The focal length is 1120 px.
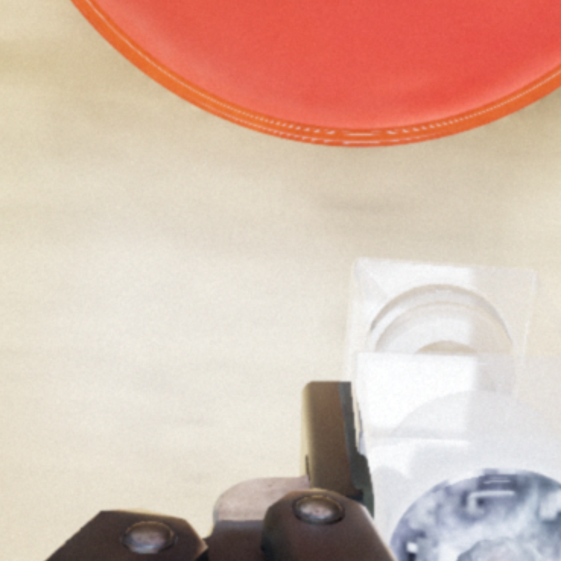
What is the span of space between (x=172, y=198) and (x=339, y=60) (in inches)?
2.13

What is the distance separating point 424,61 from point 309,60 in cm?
2.0

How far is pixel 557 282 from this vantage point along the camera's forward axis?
239mm

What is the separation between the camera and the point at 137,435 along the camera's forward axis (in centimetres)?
25.2

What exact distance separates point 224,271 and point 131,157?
0.102 feet

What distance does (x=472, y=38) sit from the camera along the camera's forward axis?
194 mm

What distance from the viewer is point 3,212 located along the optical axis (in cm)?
23.5

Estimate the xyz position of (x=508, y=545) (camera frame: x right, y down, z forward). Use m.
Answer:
(0.028, 0.032, 0.138)

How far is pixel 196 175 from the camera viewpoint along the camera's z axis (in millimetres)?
232

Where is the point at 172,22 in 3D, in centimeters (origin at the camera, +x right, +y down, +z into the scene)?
(-1.8, -4.3, 18.7)

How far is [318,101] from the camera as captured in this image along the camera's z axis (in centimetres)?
18.5

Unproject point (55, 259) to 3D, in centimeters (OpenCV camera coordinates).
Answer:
(-4.8, -0.5, 23.9)

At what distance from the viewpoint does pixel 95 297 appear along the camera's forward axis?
0.241m

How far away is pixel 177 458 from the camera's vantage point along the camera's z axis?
0.831ft

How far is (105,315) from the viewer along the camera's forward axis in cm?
24.3
